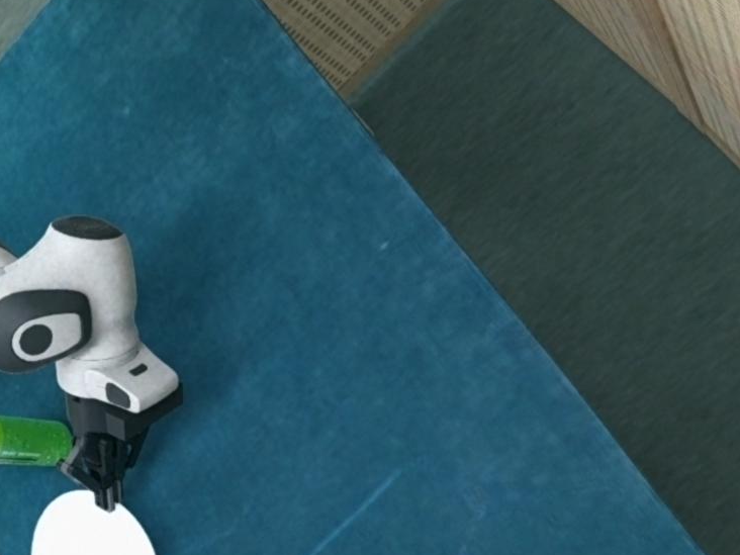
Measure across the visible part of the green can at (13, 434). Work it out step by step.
Real span ~ 5.6 cm
Edges: (12, 463), (14, 416)
Span in pixels = sqrt((14 - 12)**2 + (463 - 416)**2) = 47 px
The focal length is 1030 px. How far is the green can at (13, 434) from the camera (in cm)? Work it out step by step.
Depth = focal length * real span / span in pixels = 1030 * 5.6 / 47 = 122.7 cm
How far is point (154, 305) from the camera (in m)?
1.255
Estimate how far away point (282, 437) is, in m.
1.146
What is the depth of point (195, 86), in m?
1.260
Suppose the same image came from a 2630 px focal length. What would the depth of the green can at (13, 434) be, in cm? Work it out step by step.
Depth = focal length * real span / span in pixels = 2630 * 5.6 / 47 = 313.4 cm
